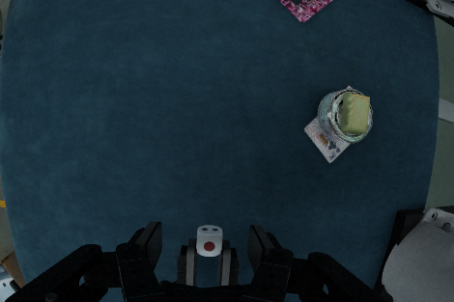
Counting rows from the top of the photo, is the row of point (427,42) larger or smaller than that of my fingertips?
Smaller.
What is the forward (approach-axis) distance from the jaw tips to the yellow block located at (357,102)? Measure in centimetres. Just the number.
7.0
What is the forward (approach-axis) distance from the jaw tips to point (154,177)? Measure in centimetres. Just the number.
13.1
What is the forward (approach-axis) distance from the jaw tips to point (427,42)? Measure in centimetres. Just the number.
11.6
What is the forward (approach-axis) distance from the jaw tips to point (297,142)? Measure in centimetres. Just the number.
12.7
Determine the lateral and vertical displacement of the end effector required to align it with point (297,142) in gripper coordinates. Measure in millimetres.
right 105 and up 59
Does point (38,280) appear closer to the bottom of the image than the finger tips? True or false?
True.
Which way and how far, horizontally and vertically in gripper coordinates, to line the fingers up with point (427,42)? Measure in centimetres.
right 34.3 and up 23.4
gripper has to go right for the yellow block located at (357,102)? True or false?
True.
